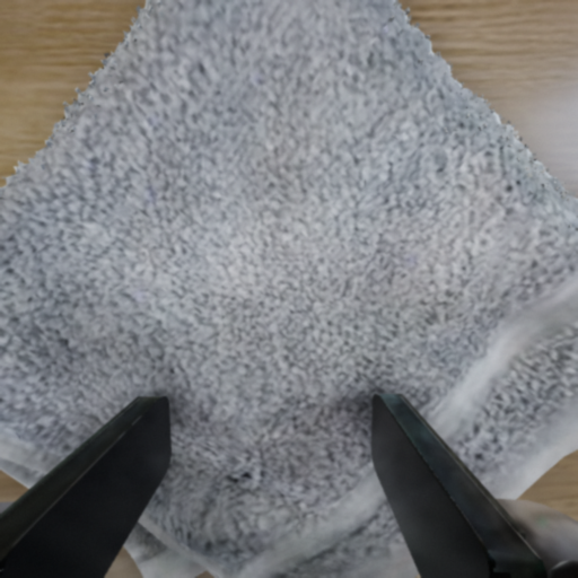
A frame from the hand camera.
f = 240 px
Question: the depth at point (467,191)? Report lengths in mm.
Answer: I'd say 65 mm.

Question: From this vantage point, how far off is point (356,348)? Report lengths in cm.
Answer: Around 7.1 cm.

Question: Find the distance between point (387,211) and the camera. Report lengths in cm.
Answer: 6.8 cm.

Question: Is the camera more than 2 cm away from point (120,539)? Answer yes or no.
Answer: yes

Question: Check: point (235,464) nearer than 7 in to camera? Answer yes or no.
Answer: yes

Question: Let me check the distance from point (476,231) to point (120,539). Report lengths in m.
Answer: That's roughly 0.110 m.

